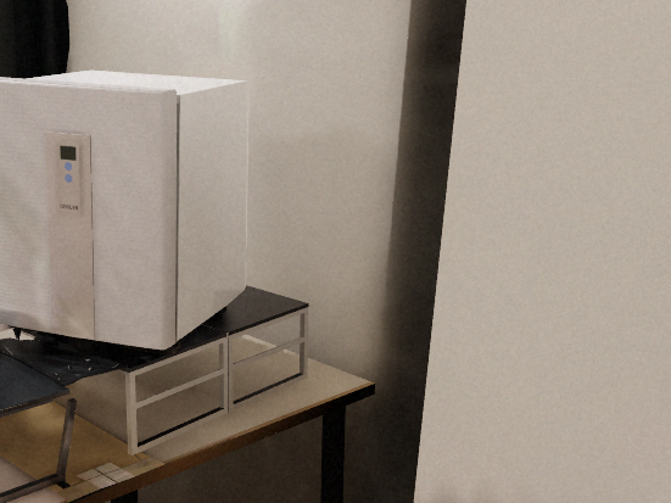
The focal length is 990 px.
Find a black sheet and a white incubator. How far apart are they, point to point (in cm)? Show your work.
Black sheet: at (50, 358), depth ≈ 172.3 cm
White incubator: at (112, 155), depth ≈ 160.0 cm
Offset across the image ≈ 36.7 cm
Depth offset = 172.3 − 160.0 = 12.3 cm
Total distance = √(offset across the image² + depth offset²) = √(36.7² + 12.3²) = 38.7 cm
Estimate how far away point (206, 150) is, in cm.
171.6
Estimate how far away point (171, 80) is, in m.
1.81
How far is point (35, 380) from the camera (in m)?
1.64
